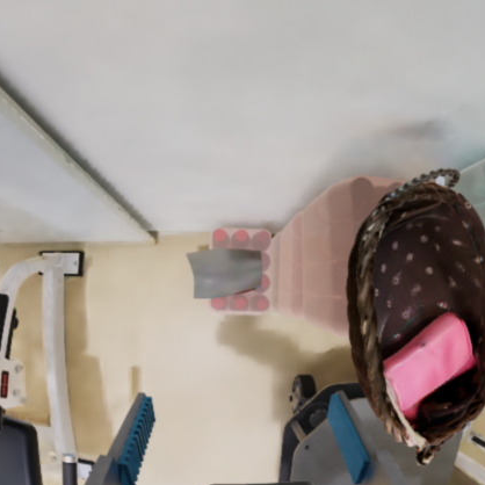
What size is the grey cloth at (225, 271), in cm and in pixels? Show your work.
Actual size ≈ 18.8 cm
Edge pixels: (193, 275), (262, 268)
Size in the image = √((262 − 193)² + (275 − 268)²) = 69 px
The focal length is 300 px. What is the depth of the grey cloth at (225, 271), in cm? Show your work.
Depth = focal length × actual size ÷ size in the image = 300 × 18.8 ÷ 69 = 81.7 cm
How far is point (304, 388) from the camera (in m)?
0.885
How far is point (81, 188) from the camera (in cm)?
50.8
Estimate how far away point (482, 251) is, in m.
0.277
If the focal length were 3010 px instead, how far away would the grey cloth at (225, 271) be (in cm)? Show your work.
Depth = focal length × actual size ÷ size in the image = 3010 × 18.8 ÷ 69 = 820.1 cm
